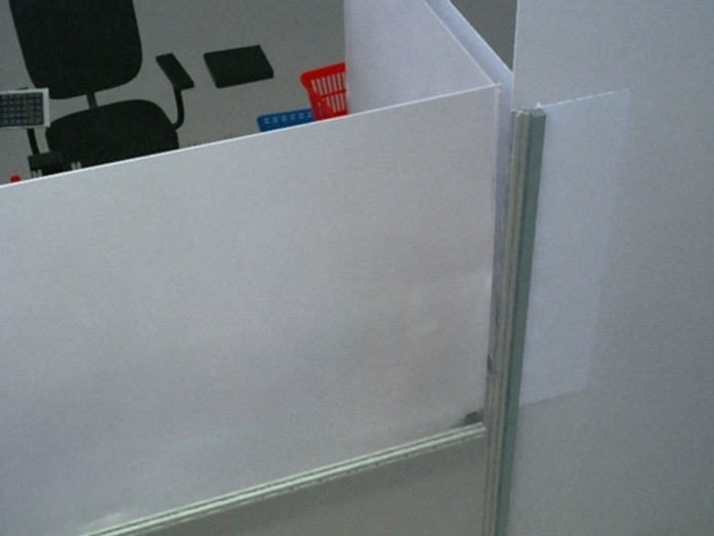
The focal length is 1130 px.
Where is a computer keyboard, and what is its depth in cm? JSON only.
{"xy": [22, 106], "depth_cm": 331.3}
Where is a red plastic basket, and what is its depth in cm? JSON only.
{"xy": [304, 76], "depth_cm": 382.9}
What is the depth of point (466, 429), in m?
2.952
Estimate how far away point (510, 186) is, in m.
2.450
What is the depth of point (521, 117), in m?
2.348
